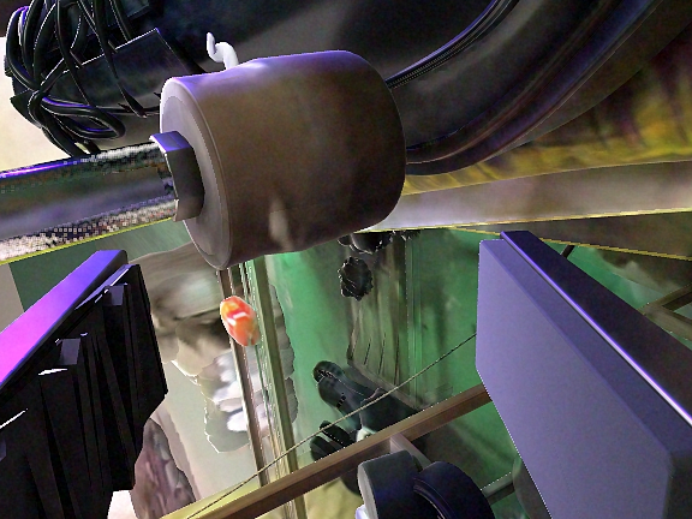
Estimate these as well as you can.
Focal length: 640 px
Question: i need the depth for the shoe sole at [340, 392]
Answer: ~2031 mm

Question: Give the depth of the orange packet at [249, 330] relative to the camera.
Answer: ~1645 mm

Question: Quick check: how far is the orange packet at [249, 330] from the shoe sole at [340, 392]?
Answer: ~510 mm

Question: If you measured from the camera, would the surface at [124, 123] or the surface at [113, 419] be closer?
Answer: the surface at [113, 419]

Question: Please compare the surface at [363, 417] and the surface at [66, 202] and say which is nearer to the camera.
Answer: the surface at [66, 202]

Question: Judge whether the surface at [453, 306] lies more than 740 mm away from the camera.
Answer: yep

